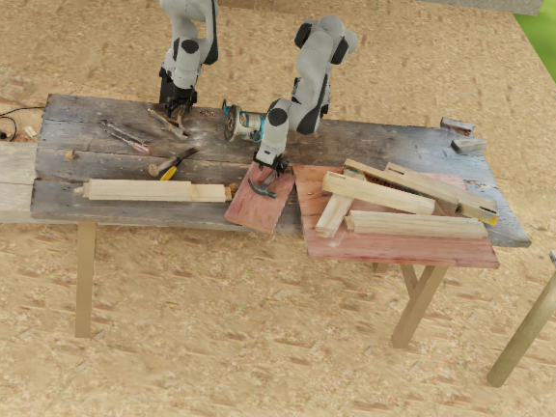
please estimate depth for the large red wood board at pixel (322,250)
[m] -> The large red wood board at pixel (322,250) sits about 2.90 m away.
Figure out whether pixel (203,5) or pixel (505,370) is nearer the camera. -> Pixel (203,5) is nearer.
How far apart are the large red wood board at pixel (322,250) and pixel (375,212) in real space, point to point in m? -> roughly 0.30 m
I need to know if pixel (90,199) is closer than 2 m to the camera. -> No.
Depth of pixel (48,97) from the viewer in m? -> Around 3.25 m.
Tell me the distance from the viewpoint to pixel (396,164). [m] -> I'd say 3.28 m.
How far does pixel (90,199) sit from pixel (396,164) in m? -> ~1.27 m
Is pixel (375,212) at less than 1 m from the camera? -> No.
